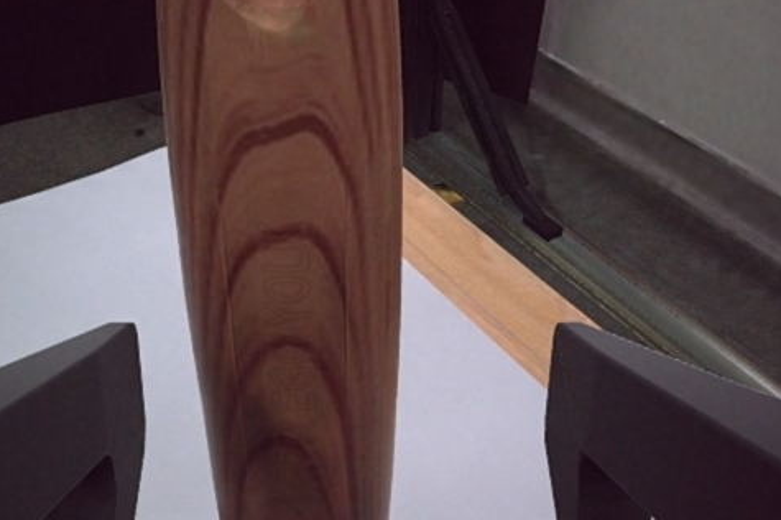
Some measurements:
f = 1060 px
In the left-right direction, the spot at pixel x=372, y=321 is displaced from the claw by 0.1 inches to the right.
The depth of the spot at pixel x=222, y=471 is 5.1 inches.
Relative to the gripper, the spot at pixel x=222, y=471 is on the left.
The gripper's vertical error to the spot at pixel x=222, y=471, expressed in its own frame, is 0.8 inches down.
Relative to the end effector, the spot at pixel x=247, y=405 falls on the left.
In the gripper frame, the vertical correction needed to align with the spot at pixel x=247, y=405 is 0.3 inches down.
